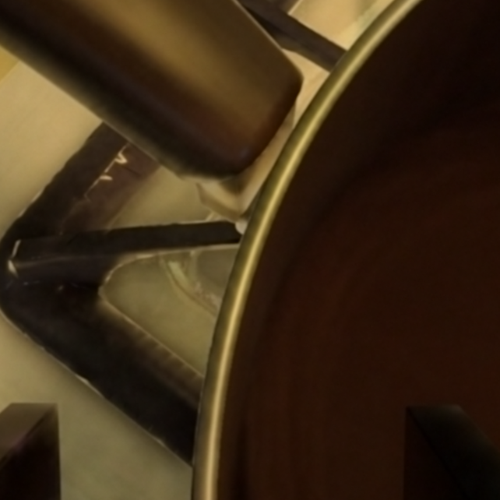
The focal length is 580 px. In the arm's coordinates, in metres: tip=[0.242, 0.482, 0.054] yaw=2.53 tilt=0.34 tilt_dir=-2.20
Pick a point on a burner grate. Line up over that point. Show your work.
Burner grate: pixel (107, 170)
Where the gripper would land: (244, 441)
Error right in the picture ≈ -0.044 m
Error up in the picture ≈ 0.079 m
Picture right, in the arm's axes = (cos(yaw), sin(yaw)) = (cos(2.53), sin(2.53)) = (-0.819, 0.574)
Picture up, in the arm's axes = (-sin(yaw), cos(yaw)) = (-0.574, -0.819)
Move = error right · picture right + error up · picture up = -0.044 · (-0.819, 0.574) + 0.079 · (-0.574, -0.819) = (-0.009, -0.090) m
Goal = tip + move = (0.242, 0.482) + (-0.009, -0.090) = (0.233, 0.392) m
Distance to move = √((-0.009)² + (-0.090)²) = 0.090 m
Lined up to begin with (within 0.02 m)? 0.090 ≥ 0.02, so no
